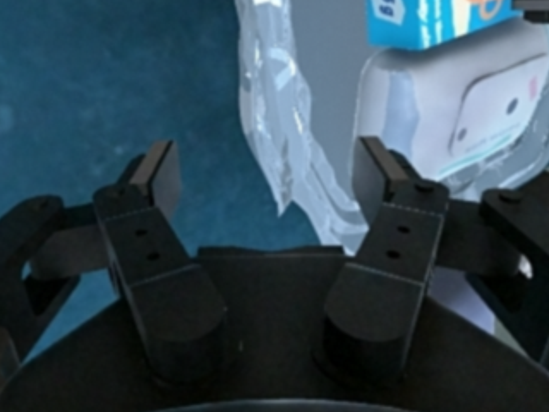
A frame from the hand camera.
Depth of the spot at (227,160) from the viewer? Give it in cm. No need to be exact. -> 30 cm
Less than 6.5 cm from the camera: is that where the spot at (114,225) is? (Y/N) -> N
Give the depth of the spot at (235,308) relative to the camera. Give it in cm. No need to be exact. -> 8 cm
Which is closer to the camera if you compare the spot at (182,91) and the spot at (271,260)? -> the spot at (271,260)
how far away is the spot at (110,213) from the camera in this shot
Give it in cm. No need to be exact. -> 10 cm
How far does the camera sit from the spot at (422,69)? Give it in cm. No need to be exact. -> 27 cm
